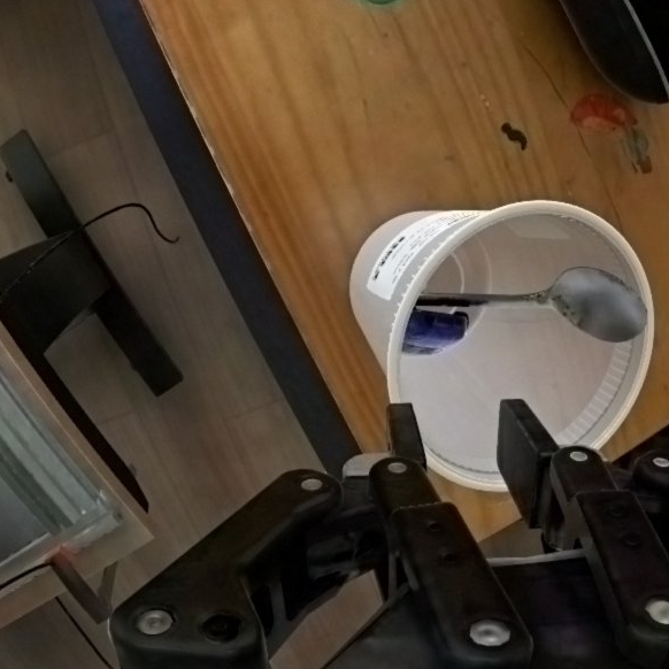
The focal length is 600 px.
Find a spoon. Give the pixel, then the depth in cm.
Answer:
(577, 301), 25.3 cm

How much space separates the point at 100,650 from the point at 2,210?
1.208 meters

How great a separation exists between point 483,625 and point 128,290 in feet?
4.101

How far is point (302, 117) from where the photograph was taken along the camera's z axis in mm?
309

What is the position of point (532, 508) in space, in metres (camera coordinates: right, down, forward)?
(0.047, 0.042, 0.134)

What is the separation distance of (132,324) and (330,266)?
908 mm

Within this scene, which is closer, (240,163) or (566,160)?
(240,163)

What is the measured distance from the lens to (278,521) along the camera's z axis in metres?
0.105

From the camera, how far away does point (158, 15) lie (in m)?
0.279

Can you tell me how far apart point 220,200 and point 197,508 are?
33.63 inches

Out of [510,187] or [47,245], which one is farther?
[47,245]

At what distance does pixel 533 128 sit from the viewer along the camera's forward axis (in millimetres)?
333

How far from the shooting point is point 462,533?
91mm

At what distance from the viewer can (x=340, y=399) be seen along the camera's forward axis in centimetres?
35.7

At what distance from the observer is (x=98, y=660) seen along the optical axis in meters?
1.476

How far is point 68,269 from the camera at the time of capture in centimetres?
92.3

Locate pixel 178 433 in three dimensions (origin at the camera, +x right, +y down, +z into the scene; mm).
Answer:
(-360, 227, 1334)

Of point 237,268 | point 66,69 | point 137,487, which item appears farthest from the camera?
point 66,69
